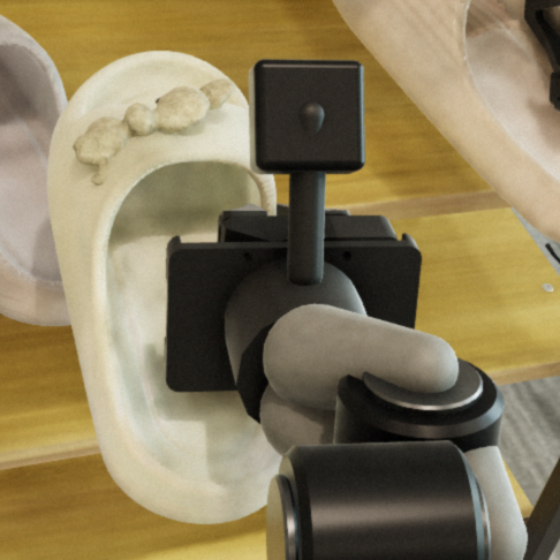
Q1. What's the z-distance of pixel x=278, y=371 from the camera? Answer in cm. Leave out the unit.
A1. 55.4

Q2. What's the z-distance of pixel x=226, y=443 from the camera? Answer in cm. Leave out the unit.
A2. 64.0

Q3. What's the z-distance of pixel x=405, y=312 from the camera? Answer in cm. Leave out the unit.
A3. 62.5

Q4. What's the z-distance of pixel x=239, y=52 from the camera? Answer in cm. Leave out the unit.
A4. 100.7

